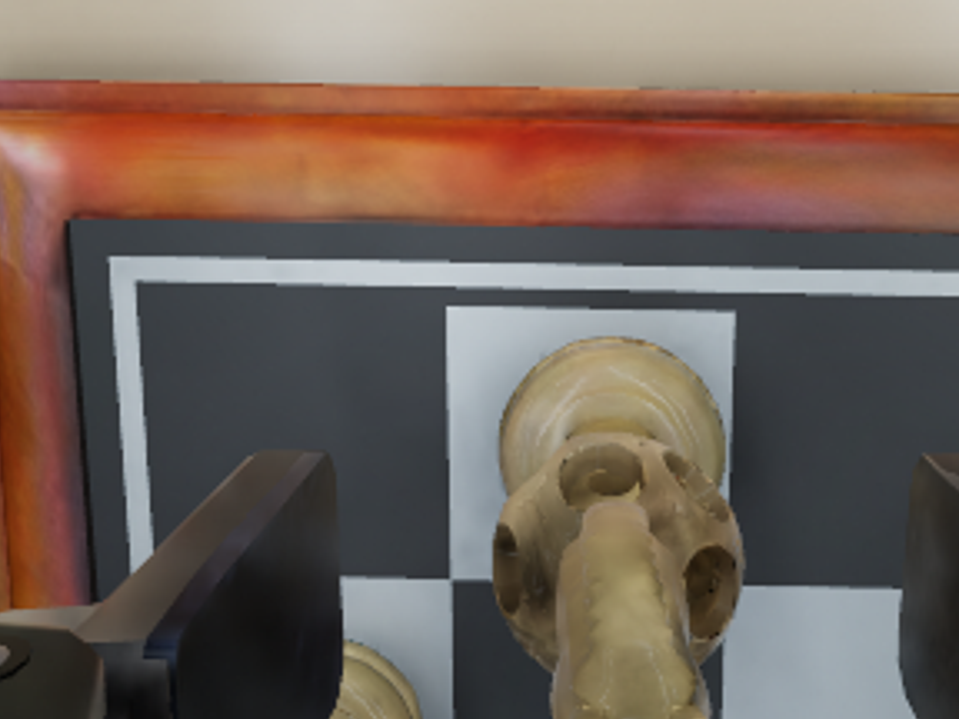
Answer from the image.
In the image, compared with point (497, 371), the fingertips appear lower.
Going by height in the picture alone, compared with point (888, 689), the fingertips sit higher.
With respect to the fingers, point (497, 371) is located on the left.
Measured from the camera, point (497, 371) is 6in away.
